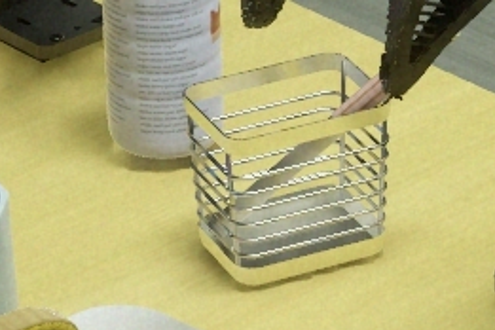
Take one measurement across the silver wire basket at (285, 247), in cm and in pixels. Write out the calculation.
Physical size ~ 12.6 cm
Edges: (281, 62), (307, 270)
Apparent size = sqrt((307 - 281)**2 + (270 - 62)**2) = 210 px
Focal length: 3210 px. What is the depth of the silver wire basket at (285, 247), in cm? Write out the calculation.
Depth = focal length * physical size / apparent size = 3210 * 12.6 / 210 = 192.6 cm
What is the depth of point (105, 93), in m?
2.115
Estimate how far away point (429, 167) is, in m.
1.997
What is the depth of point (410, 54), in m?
1.453
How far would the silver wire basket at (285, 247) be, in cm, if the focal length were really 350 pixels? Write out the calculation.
Depth = focal length * physical size / apparent size = 350 * 12.6 / 210 = 21.0 cm
